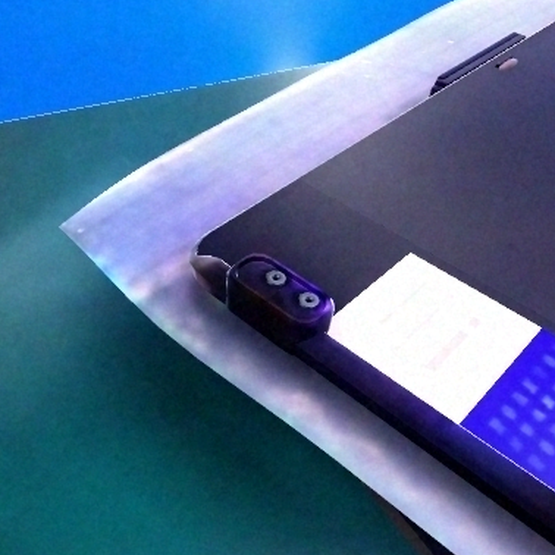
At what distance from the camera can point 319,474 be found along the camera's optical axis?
167mm

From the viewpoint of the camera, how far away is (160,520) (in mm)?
153

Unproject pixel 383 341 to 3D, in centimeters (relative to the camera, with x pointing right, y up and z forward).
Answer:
(2.3, -1.5, 14.2)

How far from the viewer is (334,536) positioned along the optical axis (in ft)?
0.509

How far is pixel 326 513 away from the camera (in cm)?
15.9

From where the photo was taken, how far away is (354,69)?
0.865 ft

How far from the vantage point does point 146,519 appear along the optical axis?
0.153m

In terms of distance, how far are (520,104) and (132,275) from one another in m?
0.152

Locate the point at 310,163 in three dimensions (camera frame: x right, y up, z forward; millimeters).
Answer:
(10, 37, 209)

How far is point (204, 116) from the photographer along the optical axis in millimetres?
293

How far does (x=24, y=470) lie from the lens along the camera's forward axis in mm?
160

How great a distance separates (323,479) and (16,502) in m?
0.081

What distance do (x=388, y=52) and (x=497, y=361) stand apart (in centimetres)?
17.8

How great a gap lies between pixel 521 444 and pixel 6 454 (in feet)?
0.421

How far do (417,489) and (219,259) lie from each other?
0.068 metres

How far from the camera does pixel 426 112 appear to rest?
22.2 cm

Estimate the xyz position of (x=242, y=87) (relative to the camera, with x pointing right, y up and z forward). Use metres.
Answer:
(-0.018, 0.093, 0.314)
